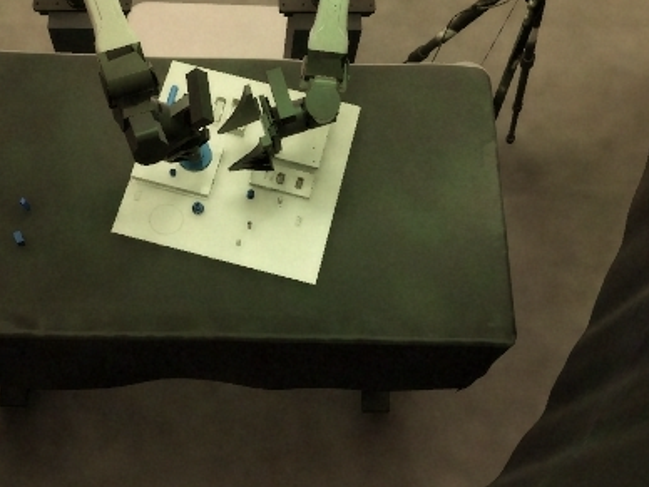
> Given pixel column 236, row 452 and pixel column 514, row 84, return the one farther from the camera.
Pixel column 514, row 84.
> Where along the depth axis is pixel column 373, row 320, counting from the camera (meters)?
1.48 m.
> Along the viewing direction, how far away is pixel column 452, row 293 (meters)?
1.52 m.
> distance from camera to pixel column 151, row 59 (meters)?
1.65 m.
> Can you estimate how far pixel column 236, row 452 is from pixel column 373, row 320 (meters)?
0.79 m.
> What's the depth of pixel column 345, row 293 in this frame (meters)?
1.50 m.
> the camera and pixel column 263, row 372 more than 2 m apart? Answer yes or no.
No.
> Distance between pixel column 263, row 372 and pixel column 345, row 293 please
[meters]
0.25 m.
